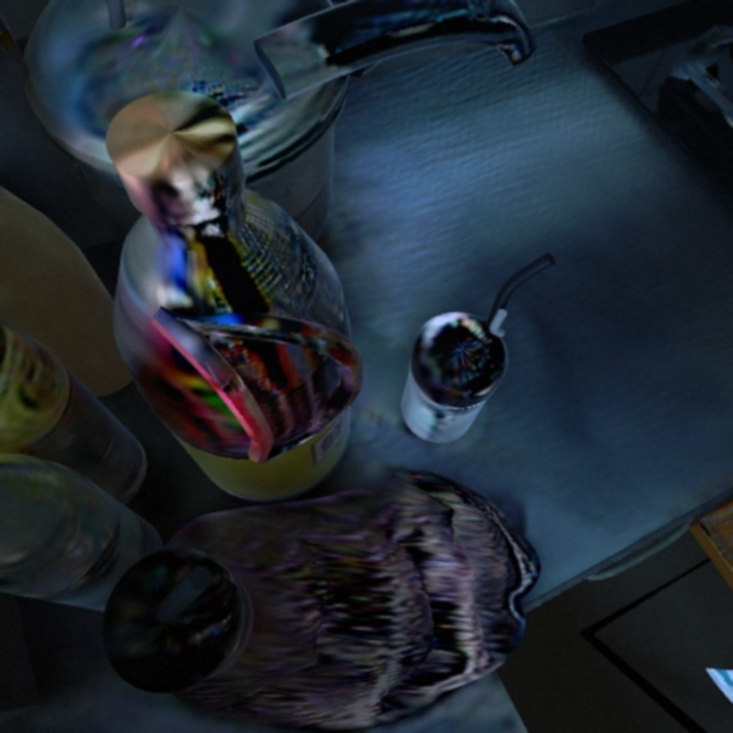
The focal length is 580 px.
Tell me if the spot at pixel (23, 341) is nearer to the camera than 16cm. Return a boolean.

false

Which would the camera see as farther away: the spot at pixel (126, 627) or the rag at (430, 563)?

rag at (430, 563)

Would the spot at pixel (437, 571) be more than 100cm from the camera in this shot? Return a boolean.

false

